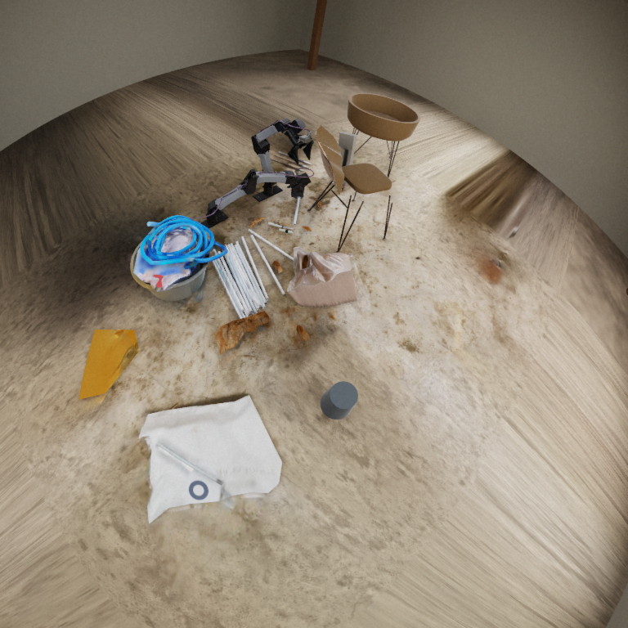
Measured from the camera, the blue hose coil located at (161,237) is 1.38 metres away.
Comparing the white sack located at (249,464) and the grey basin located at (195,283), the smaller distance from the camera belongs to the white sack.
The orange cardboard located at (108,347) appears at a camera distance of 1.32 metres.
From the viewpoint of this photo, the brown chair located at (361,172) is 1.63 metres away.
Taking depth into account, the spot at (245,437) and the brown chair located at (361,172) are 1.51 metres apart.
